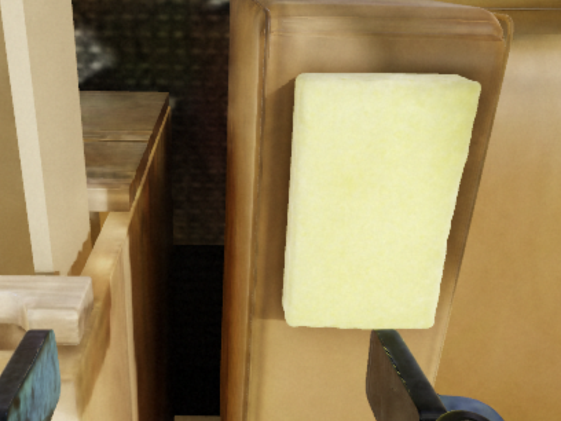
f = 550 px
**Could you tell me how far to the left or right the yellow sponge at (382,253) is from the fingers? Reply in plain English.**
7 cm to the right, approximately.

**Pick whichever of point (55,143) and point (385,51) is closer to the fingertips. Reply in plain English.**
Point (385,51) is nearer.

**How far ahead of your fingertips is the yellow sponge at (382,253), counting only the way the gripper faces? Reply in plain English.**
About 8 cm along the axis.

